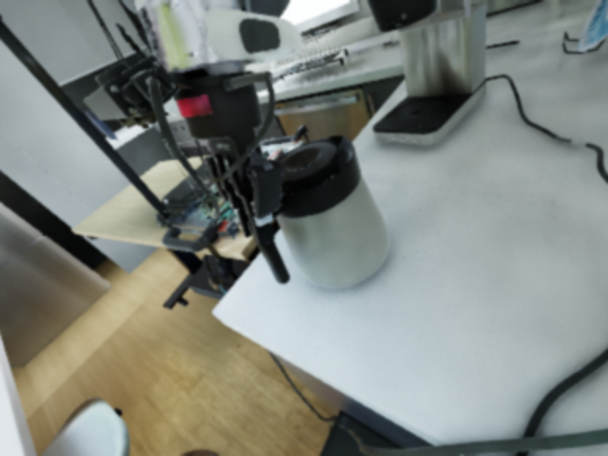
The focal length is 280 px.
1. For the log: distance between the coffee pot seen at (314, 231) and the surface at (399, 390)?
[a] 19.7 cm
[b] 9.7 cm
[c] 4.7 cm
a
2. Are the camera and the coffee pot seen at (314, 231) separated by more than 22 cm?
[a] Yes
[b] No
a
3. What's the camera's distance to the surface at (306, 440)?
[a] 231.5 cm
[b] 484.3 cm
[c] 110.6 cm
c
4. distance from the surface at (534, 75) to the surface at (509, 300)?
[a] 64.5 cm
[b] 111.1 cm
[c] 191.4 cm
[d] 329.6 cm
a
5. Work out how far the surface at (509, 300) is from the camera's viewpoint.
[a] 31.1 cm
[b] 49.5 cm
a
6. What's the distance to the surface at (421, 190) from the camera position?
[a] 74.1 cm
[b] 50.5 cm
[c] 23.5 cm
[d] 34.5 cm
b
